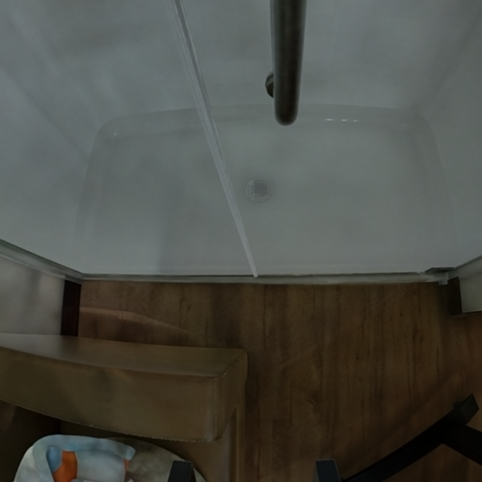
In the end effector's frame, what displacement reaches the spot at pixel (97, 466)?
A. right: 242 mm; up: 281 mm; forward: 199 mm B. right: 242 mm; down: 281 mm; forward: 199 mm C. left: 242 mm; down: 281 mm; forward: 199 mm D. left: 242 mm; up: 281 mm; forward: 199 mm
C.
Determine whether the spot at pixel (48, 469) is positioned to the right of the gripper in the frame.
A. Yes B. No
B.
How far should I advance the hand so its fingertips are level with the spot at pixel (48, 469)?
A. 126 mm B. 260 mm
A.
